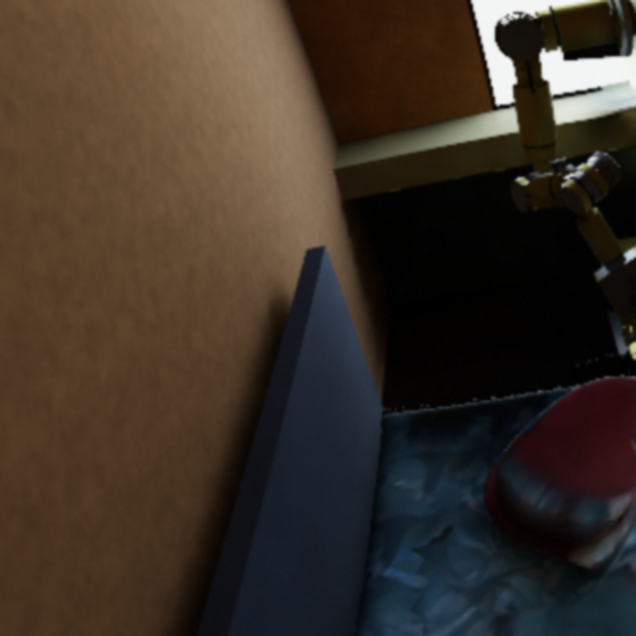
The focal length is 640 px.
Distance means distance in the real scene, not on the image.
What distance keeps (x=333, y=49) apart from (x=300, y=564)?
1.452 metres

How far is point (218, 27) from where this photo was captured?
1.157 m

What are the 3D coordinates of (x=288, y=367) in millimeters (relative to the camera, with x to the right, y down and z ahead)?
(-46, 79, 1016)

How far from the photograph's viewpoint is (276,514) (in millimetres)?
855

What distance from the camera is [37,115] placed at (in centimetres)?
62.6

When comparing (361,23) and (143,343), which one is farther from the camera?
(361,23)

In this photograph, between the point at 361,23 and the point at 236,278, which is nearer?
the point at 236,278

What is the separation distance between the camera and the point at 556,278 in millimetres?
2173

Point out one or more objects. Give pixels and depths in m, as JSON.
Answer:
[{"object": "red heart cushion", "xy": [576, 473], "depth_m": 1.057}]

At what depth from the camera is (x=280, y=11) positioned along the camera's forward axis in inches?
62.77

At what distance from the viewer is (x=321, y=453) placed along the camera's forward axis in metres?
1.067

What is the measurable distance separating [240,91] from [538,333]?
1.281 metres

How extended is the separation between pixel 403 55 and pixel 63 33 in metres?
1.287

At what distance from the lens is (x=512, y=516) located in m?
1.104

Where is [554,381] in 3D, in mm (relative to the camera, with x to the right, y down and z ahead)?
(716, 195, 1828)

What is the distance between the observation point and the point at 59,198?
25.69 inches

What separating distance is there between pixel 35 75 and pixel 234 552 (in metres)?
0.625
